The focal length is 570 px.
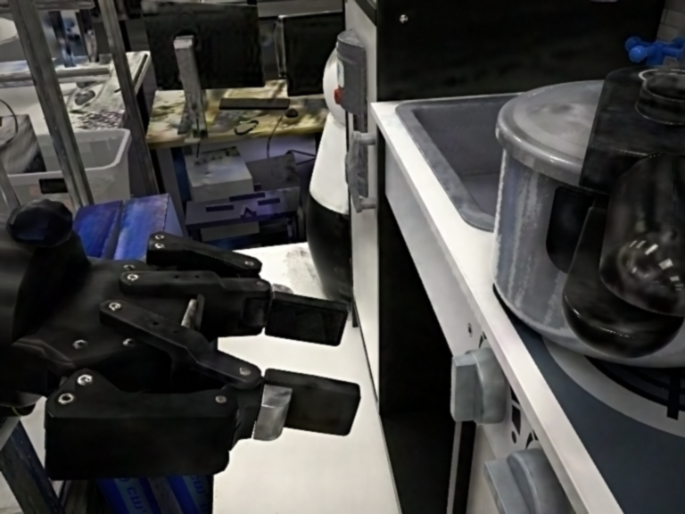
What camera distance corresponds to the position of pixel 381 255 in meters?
0.659

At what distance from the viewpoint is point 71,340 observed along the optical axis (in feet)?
0.676

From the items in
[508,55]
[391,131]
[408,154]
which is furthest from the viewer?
[508,55]

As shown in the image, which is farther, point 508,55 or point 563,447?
point 508,55

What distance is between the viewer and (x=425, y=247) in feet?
1.467

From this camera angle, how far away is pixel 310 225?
1.103 meters

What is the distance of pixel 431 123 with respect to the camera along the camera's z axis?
1.797 ft

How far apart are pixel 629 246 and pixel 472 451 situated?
296mm

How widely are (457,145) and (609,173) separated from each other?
1.251ft

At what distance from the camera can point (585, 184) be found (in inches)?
7.71

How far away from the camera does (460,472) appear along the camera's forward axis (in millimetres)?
412

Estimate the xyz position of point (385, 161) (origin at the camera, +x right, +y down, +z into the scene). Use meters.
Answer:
(0.045, -0.099, 0.594)

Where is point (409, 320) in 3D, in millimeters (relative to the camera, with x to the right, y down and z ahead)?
(84, 80, 715)

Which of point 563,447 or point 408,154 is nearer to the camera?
point 563,447

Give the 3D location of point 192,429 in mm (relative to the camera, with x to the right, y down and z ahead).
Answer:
(-49, 56, 185)

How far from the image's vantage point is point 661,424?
0.213m

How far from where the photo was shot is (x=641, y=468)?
0.197 metres

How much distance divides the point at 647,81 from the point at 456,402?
184 millimetres

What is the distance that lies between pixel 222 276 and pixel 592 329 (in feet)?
0.642

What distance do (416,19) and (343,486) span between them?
60.6 centimetres

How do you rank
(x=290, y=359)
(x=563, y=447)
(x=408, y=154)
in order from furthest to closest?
(x=290, y=359) > (x=408, y=154) > (x=563, y=447)

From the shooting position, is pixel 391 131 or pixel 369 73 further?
pixel 369 73

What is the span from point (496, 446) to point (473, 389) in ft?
0.131
